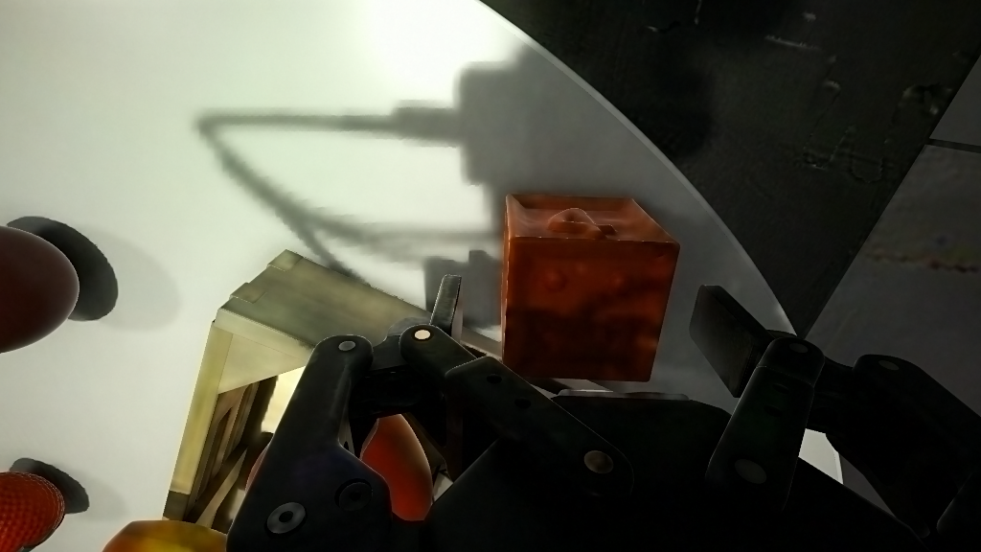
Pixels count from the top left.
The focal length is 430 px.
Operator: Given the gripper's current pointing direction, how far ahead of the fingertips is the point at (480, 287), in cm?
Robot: 2.6 cm
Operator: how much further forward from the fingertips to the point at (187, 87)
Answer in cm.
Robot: 2.6 cm
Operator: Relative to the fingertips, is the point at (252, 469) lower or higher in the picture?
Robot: lower
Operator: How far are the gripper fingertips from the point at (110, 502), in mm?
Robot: 324 mm
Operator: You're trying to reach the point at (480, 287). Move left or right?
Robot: left
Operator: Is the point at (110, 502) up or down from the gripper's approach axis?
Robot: down
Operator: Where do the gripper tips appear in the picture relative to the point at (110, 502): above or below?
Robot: above
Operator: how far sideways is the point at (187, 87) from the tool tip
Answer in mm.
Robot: left: 151 mm
